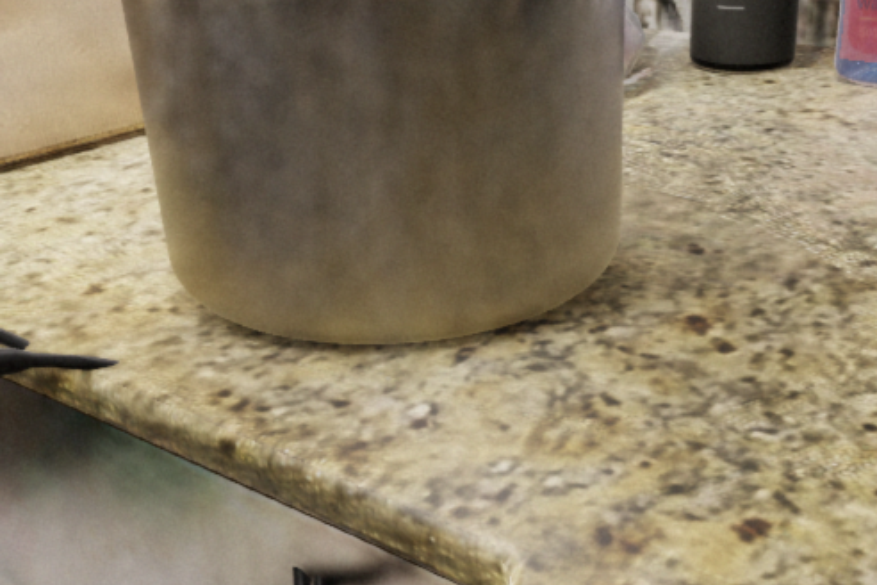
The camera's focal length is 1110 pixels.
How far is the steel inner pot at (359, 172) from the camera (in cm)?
38.6
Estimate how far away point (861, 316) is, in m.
0.410
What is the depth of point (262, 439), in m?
0.337
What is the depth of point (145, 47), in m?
0.367
